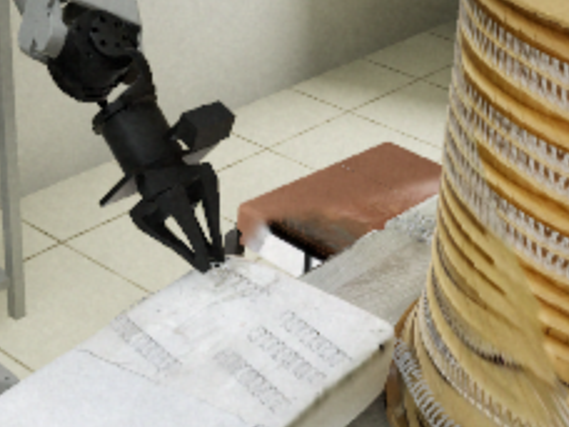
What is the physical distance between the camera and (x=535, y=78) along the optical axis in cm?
79.4

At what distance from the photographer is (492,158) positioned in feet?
2.790

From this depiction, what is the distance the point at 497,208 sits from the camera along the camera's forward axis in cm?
85.4

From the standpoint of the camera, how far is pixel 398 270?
4.092 ft

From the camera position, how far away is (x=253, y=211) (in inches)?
65.12

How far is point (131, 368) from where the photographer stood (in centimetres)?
94.8

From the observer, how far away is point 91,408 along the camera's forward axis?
90.1 centimetres

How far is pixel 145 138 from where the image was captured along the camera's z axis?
1034 mm

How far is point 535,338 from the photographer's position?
85.1 cm
